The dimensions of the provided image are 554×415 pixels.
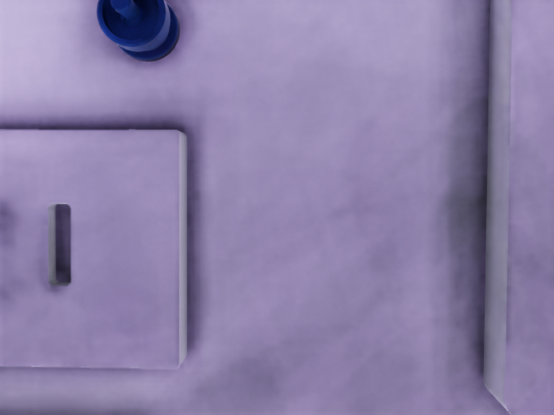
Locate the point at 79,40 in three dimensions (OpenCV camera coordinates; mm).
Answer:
(-43, -36, 135)

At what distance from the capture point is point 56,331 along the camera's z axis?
0.424 ft

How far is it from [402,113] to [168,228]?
5.6 cm

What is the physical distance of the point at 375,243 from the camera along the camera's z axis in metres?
0.135

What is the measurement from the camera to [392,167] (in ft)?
0.441

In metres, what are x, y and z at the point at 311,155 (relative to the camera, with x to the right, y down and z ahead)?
(0.008, -0.011, 0.135)

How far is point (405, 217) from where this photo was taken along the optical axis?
135 mm

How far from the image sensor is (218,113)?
0.443 feet

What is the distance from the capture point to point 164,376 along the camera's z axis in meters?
0.138

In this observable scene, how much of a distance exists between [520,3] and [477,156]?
0.032 meters

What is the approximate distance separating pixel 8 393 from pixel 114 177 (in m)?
0.056

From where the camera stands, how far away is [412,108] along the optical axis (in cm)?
13.4

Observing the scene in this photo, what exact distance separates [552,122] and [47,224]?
4.06 inches

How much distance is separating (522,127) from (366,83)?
0.034 metres

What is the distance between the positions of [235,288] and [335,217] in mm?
27

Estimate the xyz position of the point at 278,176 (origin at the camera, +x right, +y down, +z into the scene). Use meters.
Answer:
(0.000, -0.007, 0.135)

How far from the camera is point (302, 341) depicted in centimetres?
13.6

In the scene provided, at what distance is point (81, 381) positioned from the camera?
0.138m
